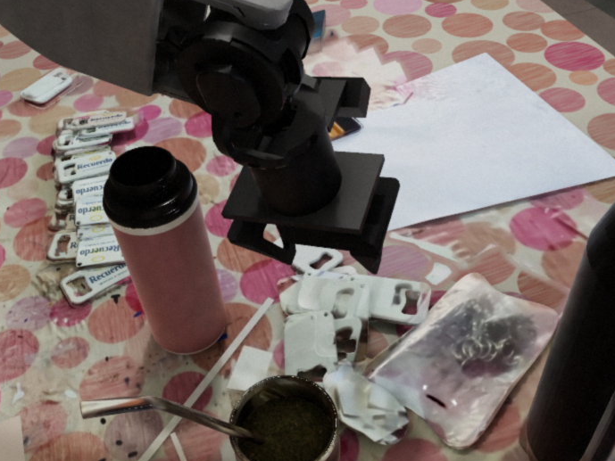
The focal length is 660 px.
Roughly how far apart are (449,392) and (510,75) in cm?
52.6

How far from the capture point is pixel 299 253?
705 millimetres

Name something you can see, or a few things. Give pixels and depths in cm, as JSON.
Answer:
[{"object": "printed bottle opener", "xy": [120, 274], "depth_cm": 70.3}, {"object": "blank bottle opener", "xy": [311, 349], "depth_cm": 61.5}]

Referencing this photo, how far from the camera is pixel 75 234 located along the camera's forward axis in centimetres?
75.0

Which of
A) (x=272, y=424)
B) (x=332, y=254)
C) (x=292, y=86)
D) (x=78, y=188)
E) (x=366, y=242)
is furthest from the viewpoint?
(x=78, y=188)

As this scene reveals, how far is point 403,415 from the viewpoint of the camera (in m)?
0.56

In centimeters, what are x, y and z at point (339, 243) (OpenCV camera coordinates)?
(2.2, 0.9, 45.1)

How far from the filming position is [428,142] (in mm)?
830

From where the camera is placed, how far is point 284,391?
0.51m

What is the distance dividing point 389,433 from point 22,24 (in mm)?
413

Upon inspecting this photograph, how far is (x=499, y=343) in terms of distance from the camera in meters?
0.60

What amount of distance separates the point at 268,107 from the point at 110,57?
0.09 meters

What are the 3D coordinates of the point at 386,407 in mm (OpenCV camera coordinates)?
(66, 150, 564)

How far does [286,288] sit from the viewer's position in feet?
2.22

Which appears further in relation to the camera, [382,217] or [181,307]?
[181,307]

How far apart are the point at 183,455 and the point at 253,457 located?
4.33 inches

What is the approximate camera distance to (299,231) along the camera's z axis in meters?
0.45

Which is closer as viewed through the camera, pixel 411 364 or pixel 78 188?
pixel 411 364
